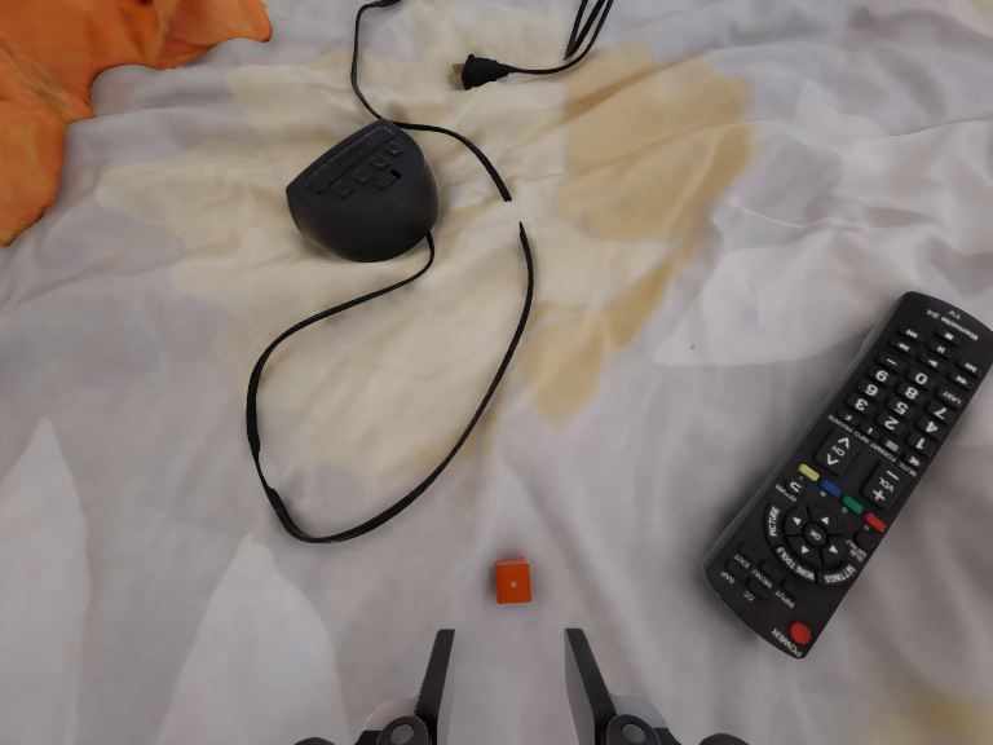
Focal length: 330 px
To line up on the black power cord at (x=286, y=516), the camera view shows the gripper should go up.
The gripper's remaining advance to be level with the small orange die at (x=510, y=576) is 33 millimeters.
The lateral offset of the black remote at (x=863, y=453) from the gripper fingertips is 173 millimeters to the right.
Lining my fingers up with the black power cord at (x=286, y=516) takes a sideways move of 114 millimeters to the left.
Before approaching the spot at pixel (x=749, y=107), the arm must first move 197 millimeters to the right and 329 millimeters up.
Right now, the spot at pixel (x=62, y=555) is 240 millimeters from the gripper tips.
On the wrist cam picture, the black remote at (x=863, y=453) is away from where the fingers aim, vertically, by 68 millimeters up.
